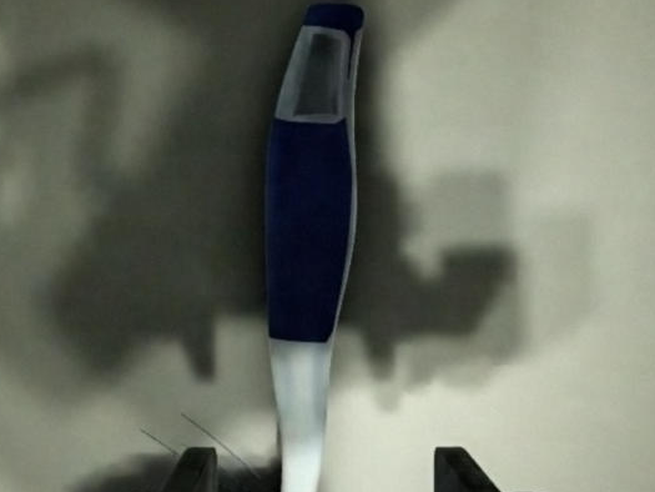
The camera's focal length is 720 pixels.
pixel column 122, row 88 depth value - 224 mm
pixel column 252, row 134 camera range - 225 mm
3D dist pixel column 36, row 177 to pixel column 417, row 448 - 145 mm
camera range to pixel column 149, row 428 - 223 mm
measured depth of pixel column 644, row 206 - 228 mm
